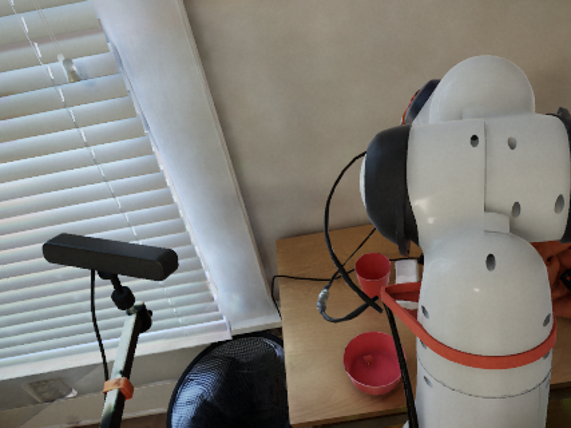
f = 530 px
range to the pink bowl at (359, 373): 3.4 ft
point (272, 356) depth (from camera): 5.0 ft
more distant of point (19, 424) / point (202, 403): point (19, 424)
